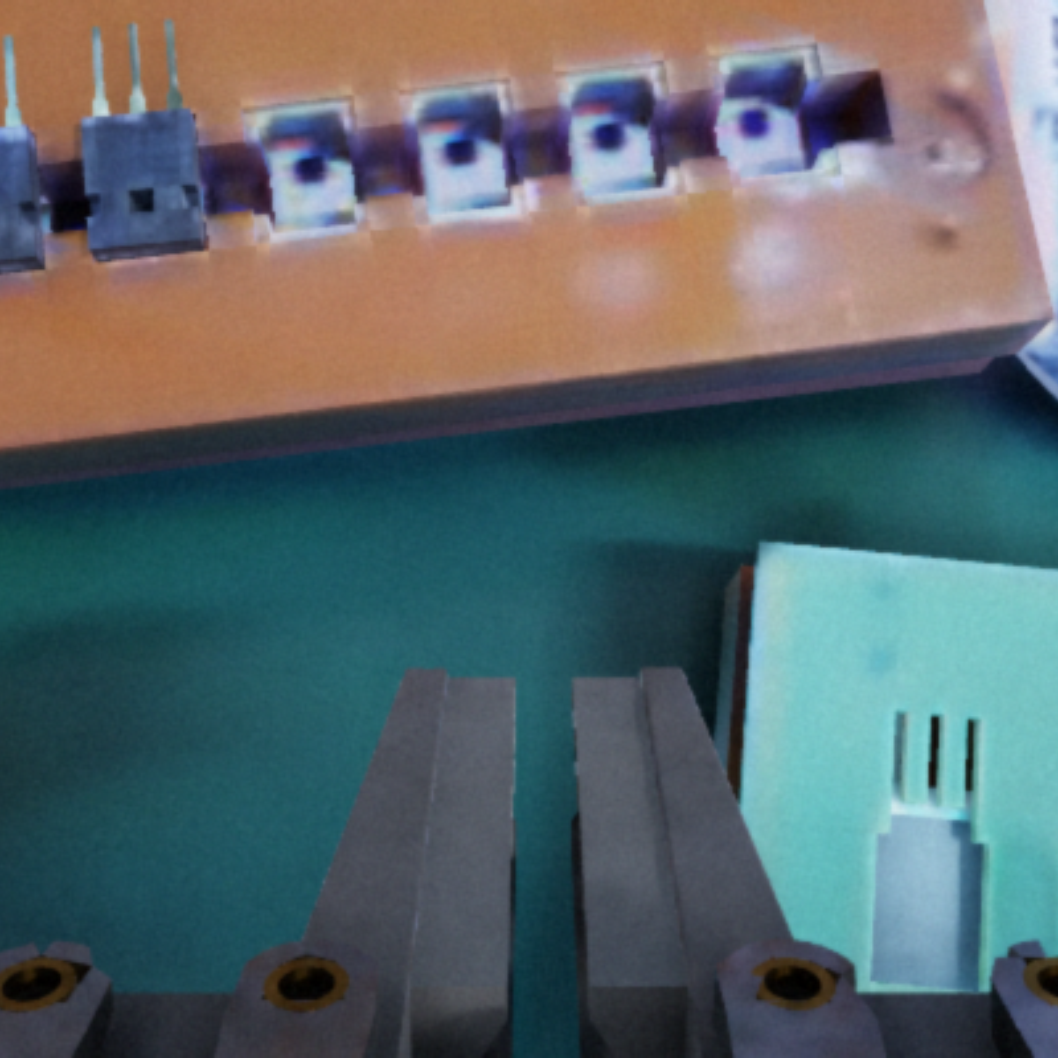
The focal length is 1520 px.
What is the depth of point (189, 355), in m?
0.219
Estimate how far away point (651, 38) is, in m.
0.232
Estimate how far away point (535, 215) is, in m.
0.225
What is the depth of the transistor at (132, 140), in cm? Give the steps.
True size ≈ 1.6 cm
Endpoints: (82, 145), (195, 136)
Size in the image = sqrt((195 - 82)^2 + (145 - 136)^2) = 113 px
Distance from the camera = focal length * true size / size in the image = 1520 * 1.6 / 113 = 21.5 cm
